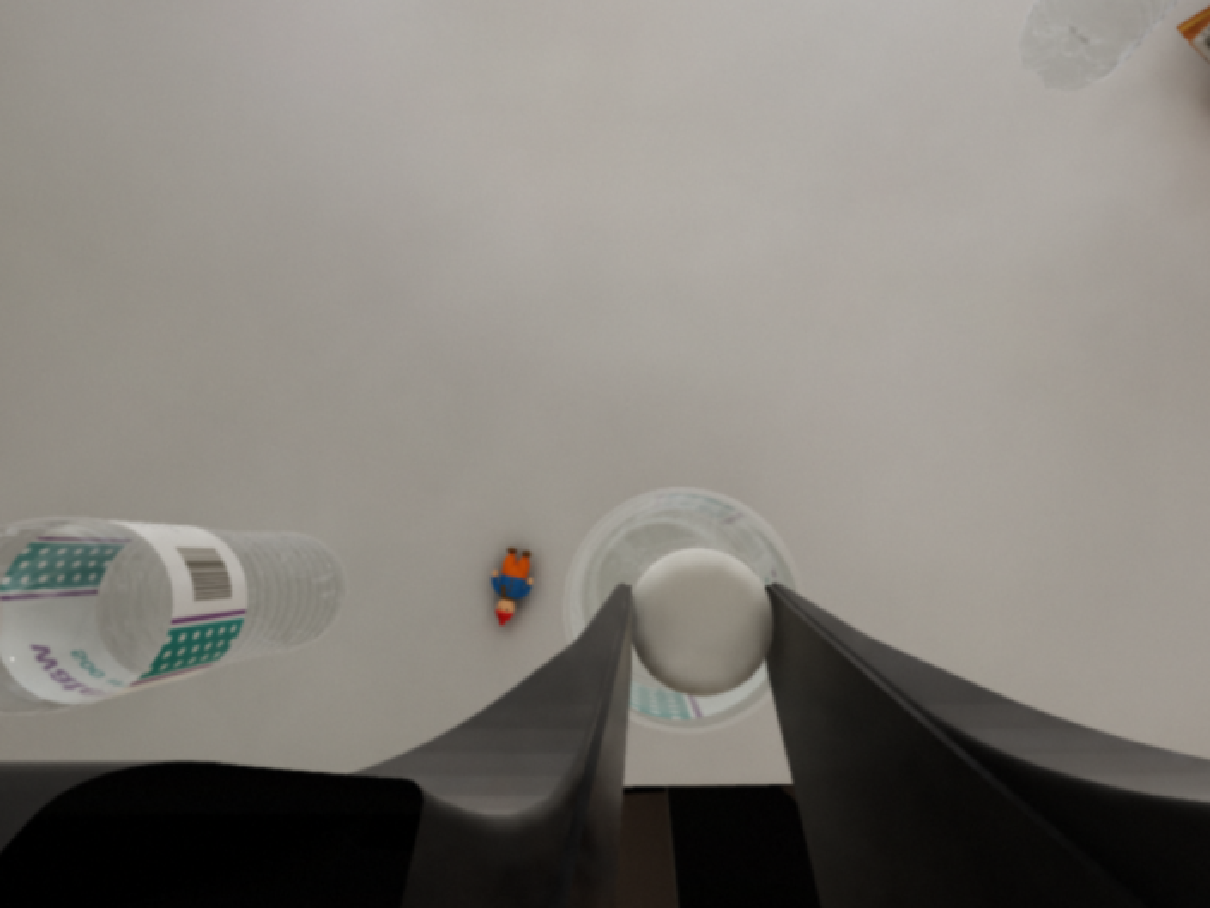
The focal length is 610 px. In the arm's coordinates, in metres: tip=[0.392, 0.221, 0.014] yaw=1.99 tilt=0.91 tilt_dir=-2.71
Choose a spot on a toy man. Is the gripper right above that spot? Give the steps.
Toy man: pixel (514, 581)
Where the gripper would land: (689, 595)
Gap right in the picture: about -0.082 m
Gap up in the picture: about -0.005 m, ignoring height (the point only appears above the landing spot because of the viewpoint)
Picture right, in the arm's axes = (cos(yaw), sin(yaw)) = (cos(1.99), sin(1.99)) = (-0.407, 0.913)
Picture up, in the arm's axes = (-sin(yaw), cos(yaw)) = (-0.913, -0.407)
Move = gap right * picture right + gap up * picture up = -0.082 * (-0.407, 0.913) + (-0.005) * (-0.913, -0.407) = (0.038, -0.073) m
Target = tip + move = (0.392, 0.221) + (0.038, -0.073) = (0.430, 0.148) m
Distance to move = sqrt(0.038^2 + (-0.073)^2) = 0.082 m
Lined up (within 0.02 m)? 0.082 >= 0.02, so no
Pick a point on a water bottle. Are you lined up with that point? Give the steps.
Water bottle: pixel (266, 594)
Where the gripper would land: (689, 595)
Gap right in the picture: about -0.175 m
Gap up in the picture: about -0.009 m
Picture right, in the arm's axes = (cos(yaw), sin(yaw)) = (cos(1.99), sin(1.99)) = (-0.407, 0.913)
Picture up, in the arm's axes = (-sin(yaw), cos(yaw)) = (-0.913, -0.407)
Move = gap right * picture right + gap up * picture up = -0.175 * (-0.407, 0.913) + (-0.009) * (-0.913, -0.407) = (0.079, -0.156) m
Target = tip + move = (0.392, 0.221) + (0.079, -0.156) = (0.471, 0.065) m
Distance to move = sqrt(0.079^2 + (-0.156)^2) = 0.175 m
Lined up (within 0.02 m)? 0.175 >= 0.02, so no
